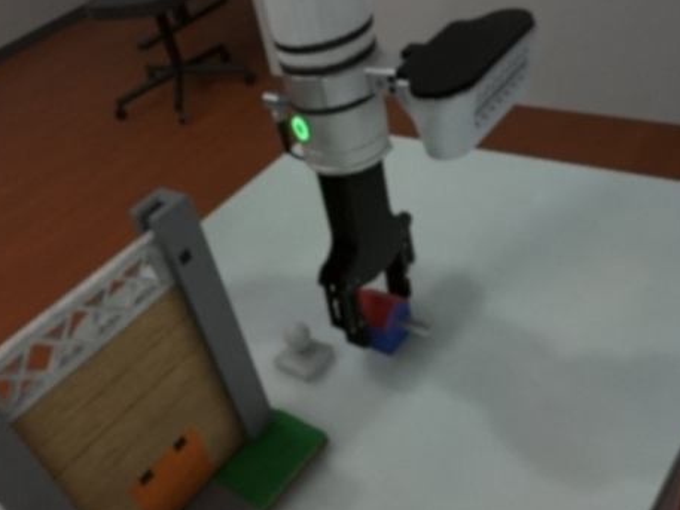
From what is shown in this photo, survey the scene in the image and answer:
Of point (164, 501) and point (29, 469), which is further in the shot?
point (164, 501)

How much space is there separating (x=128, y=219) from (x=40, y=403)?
201.7 centimetres

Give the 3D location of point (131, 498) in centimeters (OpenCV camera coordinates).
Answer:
(-13.0, 15.2, 40.0)

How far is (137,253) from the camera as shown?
36.0cm

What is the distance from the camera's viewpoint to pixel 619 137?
2.07 metres

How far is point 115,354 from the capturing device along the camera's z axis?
1.194 ft

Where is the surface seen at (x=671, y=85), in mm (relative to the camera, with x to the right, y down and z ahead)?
(907, -463, 2019)

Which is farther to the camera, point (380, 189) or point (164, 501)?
point (380, 189)

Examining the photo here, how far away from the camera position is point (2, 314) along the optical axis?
77.03 inches

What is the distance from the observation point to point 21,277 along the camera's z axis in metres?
2.10

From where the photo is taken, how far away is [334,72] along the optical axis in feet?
1.26

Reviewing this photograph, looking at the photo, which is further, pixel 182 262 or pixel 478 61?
pixel 182 262

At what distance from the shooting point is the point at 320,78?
1.269ft

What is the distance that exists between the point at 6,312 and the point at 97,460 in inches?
71.47

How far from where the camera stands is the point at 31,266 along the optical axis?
2.14 meters

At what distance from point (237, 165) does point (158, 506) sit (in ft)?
6.73

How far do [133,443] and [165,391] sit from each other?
3.7 cm
